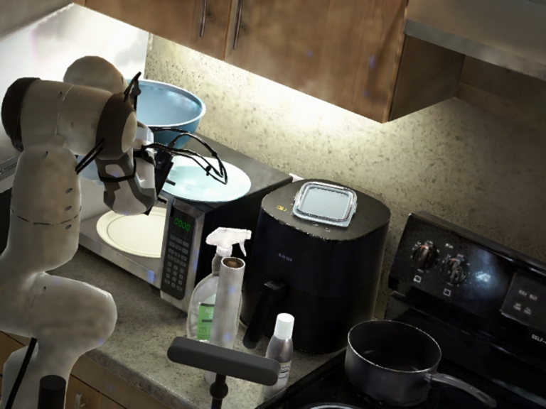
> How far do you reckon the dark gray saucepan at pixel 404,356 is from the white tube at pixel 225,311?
1.4ft
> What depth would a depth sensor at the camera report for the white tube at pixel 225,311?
7.8ft
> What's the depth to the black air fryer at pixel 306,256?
8.3ft
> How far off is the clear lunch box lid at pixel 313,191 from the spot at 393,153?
0.7ft
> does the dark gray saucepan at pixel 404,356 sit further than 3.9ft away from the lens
yes
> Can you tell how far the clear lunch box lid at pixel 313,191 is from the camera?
8.8ft
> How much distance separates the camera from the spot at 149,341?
8.5ft
